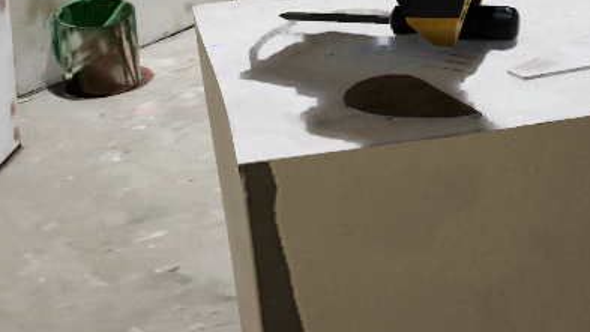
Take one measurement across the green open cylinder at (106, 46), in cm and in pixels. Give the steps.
Real span: about 10.0 cm
Endpoints: (60, 51), (137, 43)
Apparent span = sqrt((137 - 60)^2 + (51 - 43)^2) = 77 px
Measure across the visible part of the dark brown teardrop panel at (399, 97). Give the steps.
Real span: about 7.0 cm
Endpoints: (342, 97), (454, 97)
Apparent span = 454 - 342 = 112 px
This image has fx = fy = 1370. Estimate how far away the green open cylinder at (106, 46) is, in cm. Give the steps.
Distance = focal length * real span / apparent span = 1370 * 10.0 / 77 = 177.9 cm
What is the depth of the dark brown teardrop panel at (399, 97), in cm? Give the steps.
Distance = focal length * real span / apparent span = 1370 * 7.0 / 112 = 85.6 cm
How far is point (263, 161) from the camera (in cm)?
80.0
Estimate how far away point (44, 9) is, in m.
1.782
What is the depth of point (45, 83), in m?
1.806
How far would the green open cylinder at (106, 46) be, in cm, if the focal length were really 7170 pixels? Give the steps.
Distance = focal length * real span / apparent span = 7170 * 10.0 / 77 = 931.2 cm
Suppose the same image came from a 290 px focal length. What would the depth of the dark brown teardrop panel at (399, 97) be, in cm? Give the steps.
Distance = focal length * real span / apparent span = 290 * 7.0 / 112 = 18.1 cm
